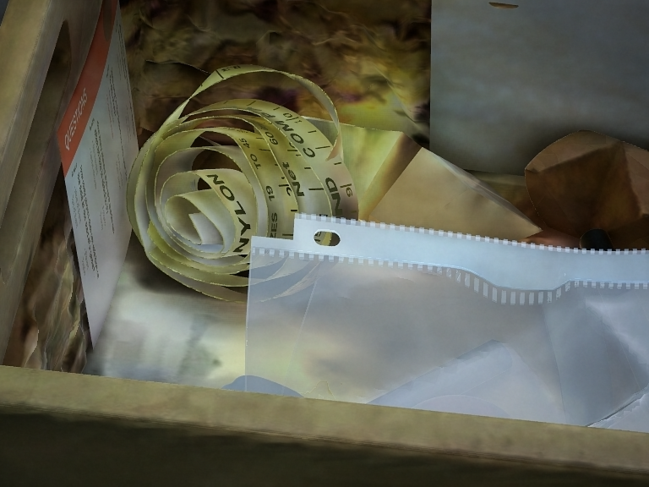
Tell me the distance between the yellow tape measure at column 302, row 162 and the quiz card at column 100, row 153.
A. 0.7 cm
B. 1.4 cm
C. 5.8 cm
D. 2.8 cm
C
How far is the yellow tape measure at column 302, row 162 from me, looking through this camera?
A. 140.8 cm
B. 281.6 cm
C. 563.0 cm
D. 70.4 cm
D
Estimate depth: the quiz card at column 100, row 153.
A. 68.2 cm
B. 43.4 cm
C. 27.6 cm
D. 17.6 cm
A
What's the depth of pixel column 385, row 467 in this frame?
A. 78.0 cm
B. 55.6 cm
B
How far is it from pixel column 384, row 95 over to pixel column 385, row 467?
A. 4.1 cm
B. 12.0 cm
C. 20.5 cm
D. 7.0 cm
C
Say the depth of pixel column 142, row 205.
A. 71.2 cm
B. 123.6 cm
A
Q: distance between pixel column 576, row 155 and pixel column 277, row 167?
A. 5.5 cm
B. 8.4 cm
B
